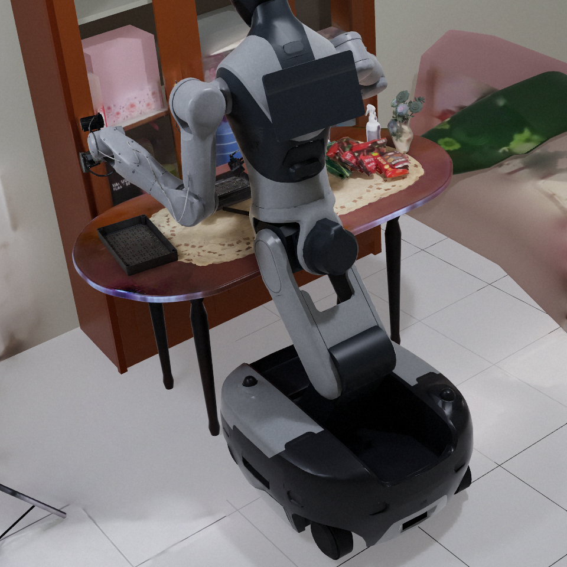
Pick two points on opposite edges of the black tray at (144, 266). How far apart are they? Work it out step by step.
True size: about 17.7 cm
Edges: (110, 253), (164, 235)
Size in pixels = sqrt((164 - 110)^2 + (253 - 235)^2) = 57 px
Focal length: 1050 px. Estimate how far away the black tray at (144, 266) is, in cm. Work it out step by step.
Distance = focal length * true size / size in pixels = 1050 * 17.7 / 57 = 326.1 cm
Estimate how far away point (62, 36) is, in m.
3.215
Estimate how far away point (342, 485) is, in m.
2.818
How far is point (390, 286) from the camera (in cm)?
366.8
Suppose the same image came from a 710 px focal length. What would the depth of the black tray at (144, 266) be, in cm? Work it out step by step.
Distance = focal length * true size / size in pixels = 710 * 17.7 / 57 = 220.5 cm
